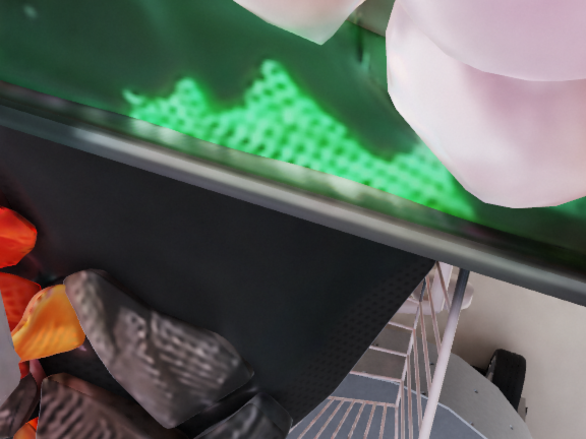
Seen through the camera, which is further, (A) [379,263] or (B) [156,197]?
(A) [379,263]

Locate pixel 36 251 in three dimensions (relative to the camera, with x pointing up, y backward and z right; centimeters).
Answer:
(-2.4, -54.8, -18.8)

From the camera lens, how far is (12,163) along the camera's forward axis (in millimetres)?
493

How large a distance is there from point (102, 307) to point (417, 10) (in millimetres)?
421

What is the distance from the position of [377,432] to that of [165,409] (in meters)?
0.470

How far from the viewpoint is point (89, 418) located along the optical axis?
21.13 inches

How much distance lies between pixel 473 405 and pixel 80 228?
59.4cm

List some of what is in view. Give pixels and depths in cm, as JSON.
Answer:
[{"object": "loose dark foam net", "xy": [201, 373], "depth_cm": 50.3}, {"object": "shopping cart", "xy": [441, 295], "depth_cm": 104.5}]

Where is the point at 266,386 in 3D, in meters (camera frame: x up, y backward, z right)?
(-0.119, -0.522, -0.019)

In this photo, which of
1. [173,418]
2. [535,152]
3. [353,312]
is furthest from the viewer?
[353,312]

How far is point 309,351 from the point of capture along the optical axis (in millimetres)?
532

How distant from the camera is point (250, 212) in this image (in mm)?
495

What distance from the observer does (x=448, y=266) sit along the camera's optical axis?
1.031 m

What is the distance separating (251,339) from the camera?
0.503m

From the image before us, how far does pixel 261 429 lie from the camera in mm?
497

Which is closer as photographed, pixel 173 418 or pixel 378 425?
pixel 173 418

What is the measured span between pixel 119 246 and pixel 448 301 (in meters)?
0.255

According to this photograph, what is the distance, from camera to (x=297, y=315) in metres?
0.521
